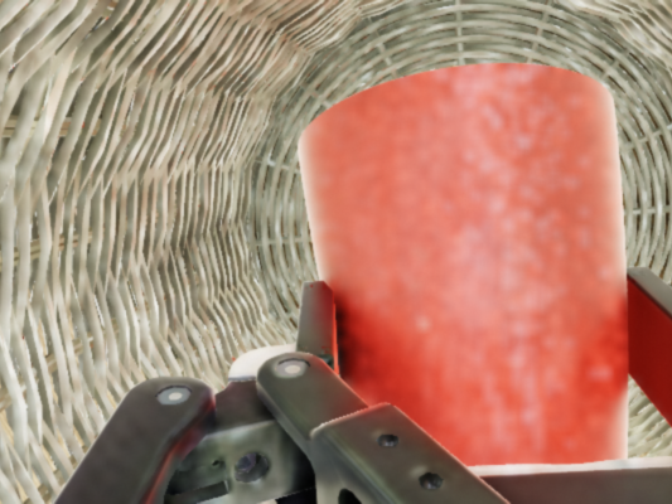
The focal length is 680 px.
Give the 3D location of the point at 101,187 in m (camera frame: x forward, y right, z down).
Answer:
(0.175, -0.060, -0.017)

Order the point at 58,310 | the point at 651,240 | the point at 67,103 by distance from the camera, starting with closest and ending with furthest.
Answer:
the point at 67,103, the point at 58,310, the point at 651,240

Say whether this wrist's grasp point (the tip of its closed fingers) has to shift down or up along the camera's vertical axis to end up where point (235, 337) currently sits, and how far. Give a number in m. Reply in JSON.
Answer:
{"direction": "down", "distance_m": 0.020}

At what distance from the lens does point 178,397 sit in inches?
4.26

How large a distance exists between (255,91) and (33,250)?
105 mm

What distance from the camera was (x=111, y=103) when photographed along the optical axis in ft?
0.532

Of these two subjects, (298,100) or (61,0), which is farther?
(298,100)

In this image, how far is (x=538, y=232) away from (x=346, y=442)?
0.205ft

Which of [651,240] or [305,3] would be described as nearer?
[305,3]

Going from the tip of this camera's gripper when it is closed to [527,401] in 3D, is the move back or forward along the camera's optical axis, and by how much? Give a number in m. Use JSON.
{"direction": "back", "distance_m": 0.040}

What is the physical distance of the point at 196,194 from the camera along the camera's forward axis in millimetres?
229

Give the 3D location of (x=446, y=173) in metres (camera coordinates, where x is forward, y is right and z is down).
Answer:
(0.131, 0.021, -0.015)

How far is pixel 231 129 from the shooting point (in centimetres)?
23.7

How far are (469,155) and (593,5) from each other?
14.2cm

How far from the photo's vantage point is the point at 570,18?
249mm

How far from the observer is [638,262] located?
0.272 m

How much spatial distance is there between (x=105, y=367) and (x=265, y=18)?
10.9 centimetres

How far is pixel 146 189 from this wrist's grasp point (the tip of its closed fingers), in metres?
0.097

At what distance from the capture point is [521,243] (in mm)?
128

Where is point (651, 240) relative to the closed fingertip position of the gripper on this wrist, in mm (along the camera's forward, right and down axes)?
(100, 92, -17)

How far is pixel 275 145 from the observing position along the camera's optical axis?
27.6 centimetres

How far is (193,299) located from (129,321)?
0.128ft

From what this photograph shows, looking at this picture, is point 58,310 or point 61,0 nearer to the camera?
point 61,0

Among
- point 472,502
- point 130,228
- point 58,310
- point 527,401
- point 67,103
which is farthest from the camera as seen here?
point 130,228

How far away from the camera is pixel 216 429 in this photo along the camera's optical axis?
10.8 cm

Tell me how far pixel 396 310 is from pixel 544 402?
32 mm

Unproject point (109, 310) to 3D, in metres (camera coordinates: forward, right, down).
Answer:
(0.195, -0.064, 0.017)
